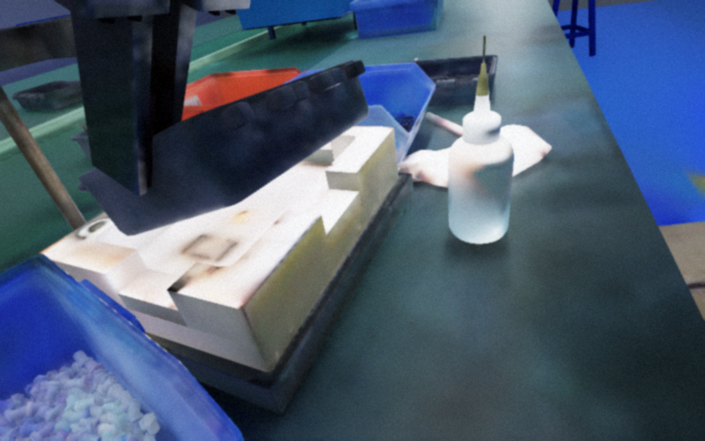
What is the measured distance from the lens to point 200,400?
0.390 feet

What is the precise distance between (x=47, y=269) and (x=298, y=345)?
0.121 meters

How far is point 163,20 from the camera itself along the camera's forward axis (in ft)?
0.406

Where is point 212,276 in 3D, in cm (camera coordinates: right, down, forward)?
(-5.9, 2.3, 16.4)

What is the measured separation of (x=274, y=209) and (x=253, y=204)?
1.9 cm

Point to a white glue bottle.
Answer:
(475, 178)

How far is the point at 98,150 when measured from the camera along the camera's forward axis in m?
0.147

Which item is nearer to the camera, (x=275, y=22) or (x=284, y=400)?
(x=284, y=400)

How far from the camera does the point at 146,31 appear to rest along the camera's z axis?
113 millimetres

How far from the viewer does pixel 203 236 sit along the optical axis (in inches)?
9.19

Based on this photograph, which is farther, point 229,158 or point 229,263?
point 229,263

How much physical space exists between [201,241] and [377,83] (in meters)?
0.256

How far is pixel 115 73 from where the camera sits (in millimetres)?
121

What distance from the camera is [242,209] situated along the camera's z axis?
253mm

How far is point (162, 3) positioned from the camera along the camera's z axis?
105 millimetres

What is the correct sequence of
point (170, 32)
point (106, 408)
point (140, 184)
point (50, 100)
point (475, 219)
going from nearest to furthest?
point (170, 32) → point (140, 184) → point (106, 408) → point (475, 219) → point (50, 100)

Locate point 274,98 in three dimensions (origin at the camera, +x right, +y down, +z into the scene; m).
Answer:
(-0.032, -0.050, 0.159)

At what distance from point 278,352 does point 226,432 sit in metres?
0.051
